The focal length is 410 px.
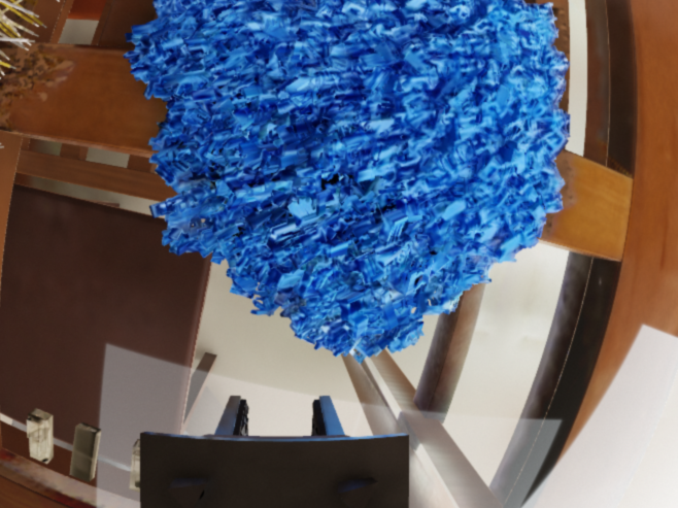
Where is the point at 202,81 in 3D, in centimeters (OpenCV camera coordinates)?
(-5.0, -6.4, 13.6)

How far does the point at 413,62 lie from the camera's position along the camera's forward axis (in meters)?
0.146

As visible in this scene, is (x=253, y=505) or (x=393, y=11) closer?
(x=253, y=505)

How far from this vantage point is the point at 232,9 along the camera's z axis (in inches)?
5.35

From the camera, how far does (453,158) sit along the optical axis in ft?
0.487

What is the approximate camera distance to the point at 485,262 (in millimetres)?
165

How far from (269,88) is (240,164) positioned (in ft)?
0.117

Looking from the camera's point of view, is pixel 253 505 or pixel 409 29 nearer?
pixel 253 505

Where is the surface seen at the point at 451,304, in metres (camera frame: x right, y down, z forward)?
(0.047, 0.021, 0.163)

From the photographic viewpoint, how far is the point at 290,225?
14.9 centimetres

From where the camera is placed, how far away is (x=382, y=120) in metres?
0.147

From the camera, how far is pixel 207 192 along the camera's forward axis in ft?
0.476

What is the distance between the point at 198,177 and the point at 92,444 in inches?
5.27

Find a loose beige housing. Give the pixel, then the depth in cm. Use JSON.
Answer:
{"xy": [88, 464], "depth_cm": 14.8}

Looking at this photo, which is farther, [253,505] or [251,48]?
[251,48]

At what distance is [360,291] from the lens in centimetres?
15.5

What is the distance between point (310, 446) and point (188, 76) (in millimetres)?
138
